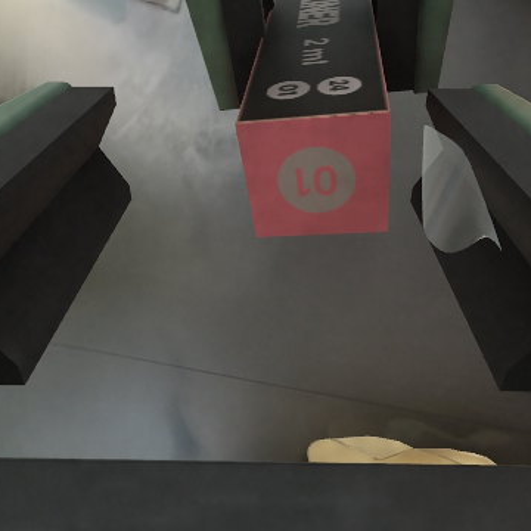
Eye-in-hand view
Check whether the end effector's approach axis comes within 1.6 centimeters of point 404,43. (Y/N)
N.
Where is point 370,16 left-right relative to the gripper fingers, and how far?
2.0 centimeters right.
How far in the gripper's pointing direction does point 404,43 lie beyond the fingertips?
1.2 centimeters.
